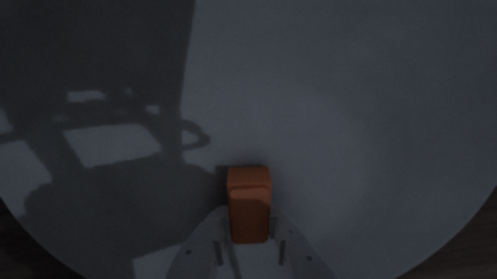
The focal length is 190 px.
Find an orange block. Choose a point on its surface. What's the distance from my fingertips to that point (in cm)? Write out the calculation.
Where the fingertips would meet: pixel (228, 208), depth: about 8.3 cm
Orange block: pixel (249, 192), depth: about 6.7 cm
Ahead = object depth - fingertip depth = 6.7 - 8.3 = -1.6 cm
Right of the fingertips: about 0.9 cm
Down from the fingertips: about -1.1 cm
Total distance = sqrt(ahead^2 + right^2 + down^2) = sqrt((-1.6)^2 + 0.9^2 + (-1.1)^2) = 2.1 cm
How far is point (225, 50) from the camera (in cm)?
5.5
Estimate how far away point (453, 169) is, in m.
0.070
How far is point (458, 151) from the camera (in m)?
0.066
